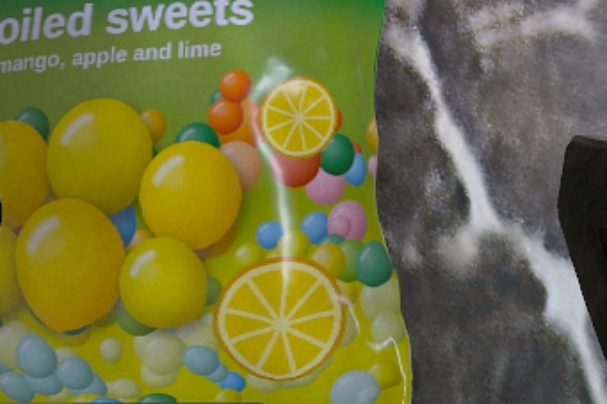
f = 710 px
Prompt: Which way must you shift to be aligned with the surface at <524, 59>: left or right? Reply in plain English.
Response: Relative to the end effector, the surface at <524, 59> falls on the right.

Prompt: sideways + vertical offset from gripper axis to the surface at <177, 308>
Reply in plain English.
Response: The gripper is lined up with the surface at <177, 308> once it moves 2.1 centimetres to the left and 4.5 centimetres down.

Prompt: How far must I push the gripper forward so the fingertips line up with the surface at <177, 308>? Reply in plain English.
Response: The forward distance from the fingertips along the approach axis to the surface at <177, 308> is 2.0 centimetres.

